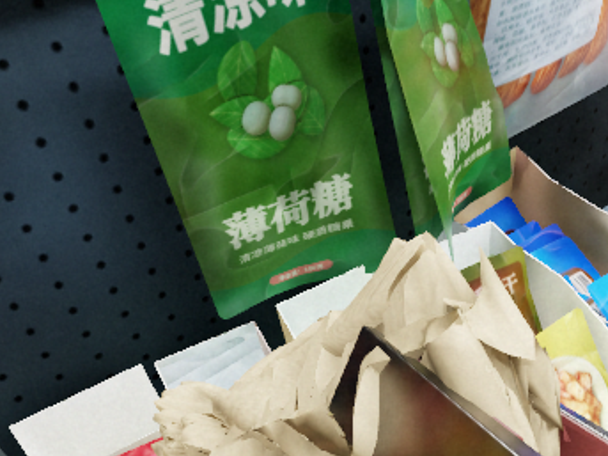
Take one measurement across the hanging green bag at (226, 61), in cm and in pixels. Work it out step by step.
Physical size ~ 13.0 cm
Edge pixels: (131, 91), (352, 22)
Size in the image = sqrt((352 - 131)**2 + (91 - 22)**2) = 232 px
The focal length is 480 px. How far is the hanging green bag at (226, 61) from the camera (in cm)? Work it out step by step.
Depth = focal length * physical size / size in the image = 480 * 13.0 / 232 = 26.9 cm
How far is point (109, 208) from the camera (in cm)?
31.1
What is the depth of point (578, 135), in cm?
52.3
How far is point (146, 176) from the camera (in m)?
0.32
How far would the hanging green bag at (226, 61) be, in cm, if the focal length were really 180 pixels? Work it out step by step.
Depth = focal length * physical size / size in the image = 180 * 13.0 / 232 = 10.1 cm
